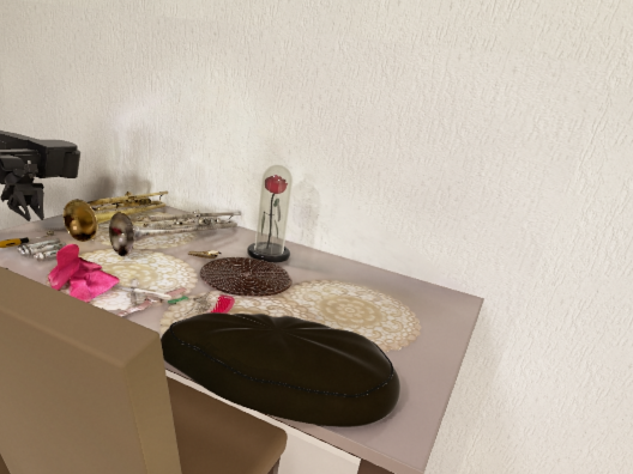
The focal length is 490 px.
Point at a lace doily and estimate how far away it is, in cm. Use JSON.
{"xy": [356, 313], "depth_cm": 122.3}
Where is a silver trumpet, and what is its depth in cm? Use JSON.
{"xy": [124, 232], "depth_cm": 138.5}
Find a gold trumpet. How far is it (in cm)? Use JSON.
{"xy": [86, 218], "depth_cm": 145.8}
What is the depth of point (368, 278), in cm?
143.9
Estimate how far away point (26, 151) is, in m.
1.485
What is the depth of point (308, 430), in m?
0.846
